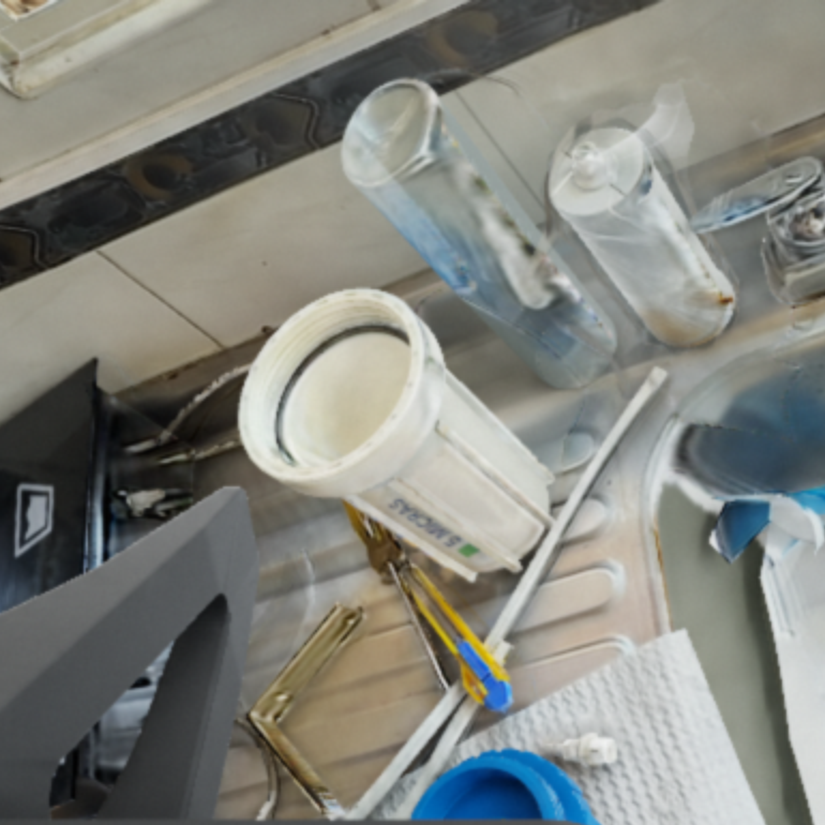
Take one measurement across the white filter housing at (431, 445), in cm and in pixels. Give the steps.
True size ≈ 19.6 cm
Edges: (264, 345), (550, 516)
Size in the image = sqrt((550 - 264)^2 + (516 - 345)^2) = 333 px
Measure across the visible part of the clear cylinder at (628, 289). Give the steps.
True size ≈ 16.7 cm
Edges: (580, 122), (666, 419)
Size in the image = sqrt((666 - 580)^2 + (419 - 122)^2) = 309 px
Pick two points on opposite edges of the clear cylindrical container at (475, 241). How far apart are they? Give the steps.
True size ≈ 6.0 cm
Edges: (437, 271), (520, 207)
Size in the image = sqrt((520 - 437)^2 + (271 - 207)^2) = 105 px
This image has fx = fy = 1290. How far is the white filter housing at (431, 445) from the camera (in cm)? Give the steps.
Distance = focal length * true size / size in the image = 1290 * 19.6 / 333 = 75.9 cm
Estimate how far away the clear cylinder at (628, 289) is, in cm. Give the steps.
Distance = focal length * true size / size in the image = 1290 * 16.7 / 309 = 69.7 cm
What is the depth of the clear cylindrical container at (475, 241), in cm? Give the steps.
Distance = focal length * true size / size in the image = 1290 * 6.0 / 105 = 73.7 cm
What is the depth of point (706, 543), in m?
0.85
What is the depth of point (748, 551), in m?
0.91
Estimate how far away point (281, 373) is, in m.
0.70
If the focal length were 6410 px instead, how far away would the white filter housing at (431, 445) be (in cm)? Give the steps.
Distance = focal length * true size / size in the image = 6410 * 19.6 / 333 = 377.3 cm
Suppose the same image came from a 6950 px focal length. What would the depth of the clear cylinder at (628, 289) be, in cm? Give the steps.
Distance = focal length * true size / size in the image = 6950 * 16.7 / 309 = 375.6 cm
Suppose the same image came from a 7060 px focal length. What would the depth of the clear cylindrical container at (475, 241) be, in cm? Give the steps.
Distance = focal length * true size / size in the image = 7060 * 6.0 / 105 = 403.4 cm
